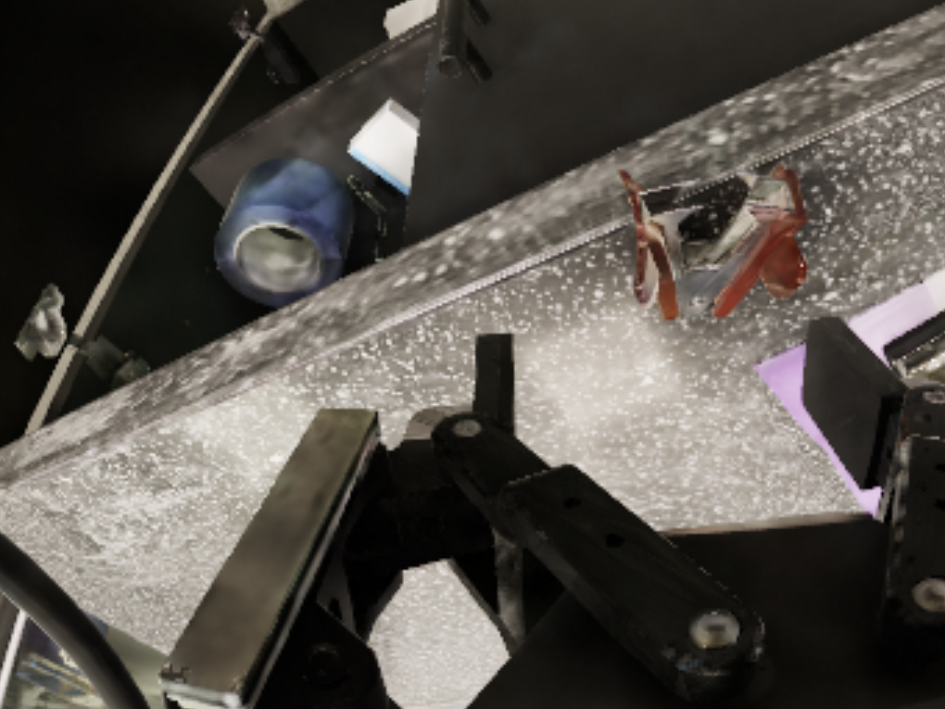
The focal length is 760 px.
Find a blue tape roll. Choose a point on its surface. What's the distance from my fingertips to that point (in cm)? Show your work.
Where the fingertips would meet: pixel (658, 353), depth ≈ 16.9 cm
Blue tape roll: pixel (282, 201), depth ≈ 58.5 cm
Forward = object depth − fingertip depth = 58.5 − 16.9 = 41.6 cm
Right of the fingertips ≈ -21.0 cm
Down from the fingertips ≈ -6.7 cm
Straight-line distance = √(forward² + right² + down²) = √(41.6² + (-21.0)² + (-6.7)²) = 47.1 cm
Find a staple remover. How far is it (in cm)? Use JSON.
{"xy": [718, 279], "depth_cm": 20.2}
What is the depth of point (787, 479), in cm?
30.1
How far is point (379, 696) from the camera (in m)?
0.069
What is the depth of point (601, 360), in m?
0.248
